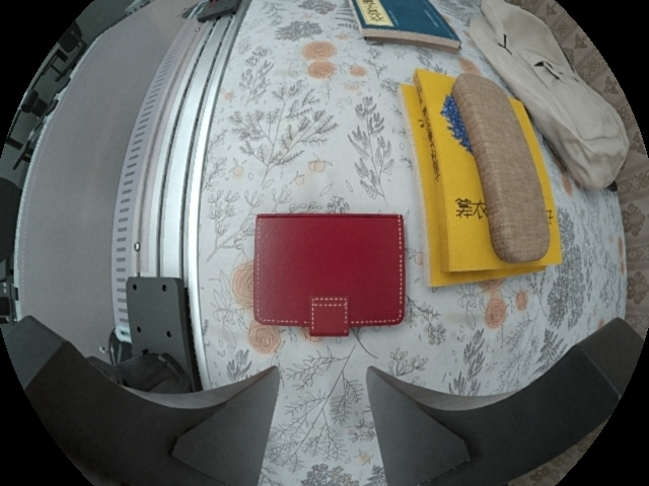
Query: distance from camera to the spot at pixel x=130, y=406 in m?
Result: 0.019
Query: Taking depth into account, what's the distance between the yellow book at x=415, y=137 and the brown elongated case at x=513, y=219 in m?
Result: 0.102
Query: is the camera less than 0.09 metres away from the dark blue book at x=448, y=49
Result: no
Query: closest to cam between the brown elongated case at x=513, y=219 and the yellow book at x=415, y=137?
Result: brown elongated case
Query: From the camera, how far is the beige bag at x=524, y=83 in m?
Result: 0.164
Query: From the camera's point of view, which is nearer: the spot at pixel x=357, y=323 or the spot at pixel x=432, y=9?
Result: spot at pixel x=357, y=323
Query: For this image, determine the depth of the spot at pixel x=185, y=229. Give it in m.
Result: 0.186
